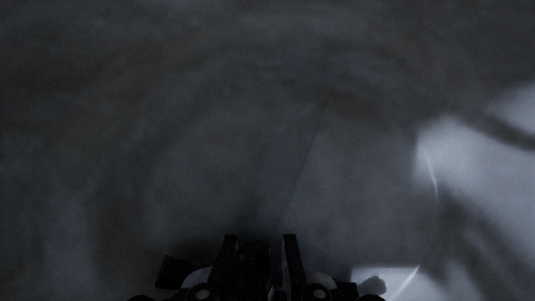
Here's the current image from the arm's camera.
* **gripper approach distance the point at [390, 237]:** 0.7 cm
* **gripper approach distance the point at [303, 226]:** 0.6 cm
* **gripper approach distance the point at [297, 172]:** 0.6 cm
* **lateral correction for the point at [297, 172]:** right
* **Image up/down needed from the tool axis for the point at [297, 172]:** up
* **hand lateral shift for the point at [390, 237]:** right by 7.5 cm
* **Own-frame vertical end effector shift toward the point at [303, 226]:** up
